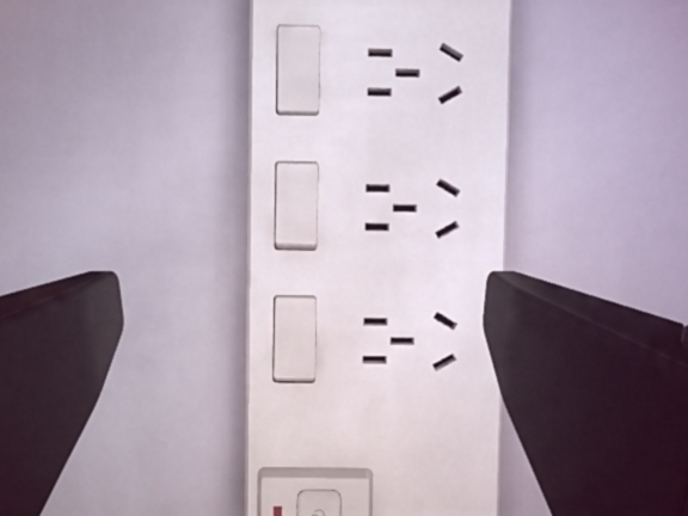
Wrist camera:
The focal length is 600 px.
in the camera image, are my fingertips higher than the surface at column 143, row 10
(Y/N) N.
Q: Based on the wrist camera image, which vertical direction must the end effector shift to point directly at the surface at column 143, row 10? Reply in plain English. Up.
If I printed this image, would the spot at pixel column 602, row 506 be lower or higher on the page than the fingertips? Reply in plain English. In the image, the spot at pixel column 602, row 506 appears lower than the fingertips.
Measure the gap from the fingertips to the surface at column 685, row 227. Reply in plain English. approx 19.0 centimeters
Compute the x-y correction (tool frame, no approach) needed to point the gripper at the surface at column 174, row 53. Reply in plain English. 5.2 centimeters left and 3.7 centimeters up to line up with the surface at column 174, row 53.
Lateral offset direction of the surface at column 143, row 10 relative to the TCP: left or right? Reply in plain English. The surface at column 143, row 10? left.
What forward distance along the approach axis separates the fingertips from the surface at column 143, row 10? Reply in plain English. Looks like 14.8 centimeters.
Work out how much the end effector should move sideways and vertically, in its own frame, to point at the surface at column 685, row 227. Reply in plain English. The sideways and vertical offset from the gripper's axis to the surface at column 685, row 227 is 14.0 centimeters right and 2.5 centimeters down.
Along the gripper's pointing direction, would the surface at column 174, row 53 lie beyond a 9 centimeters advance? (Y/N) Y
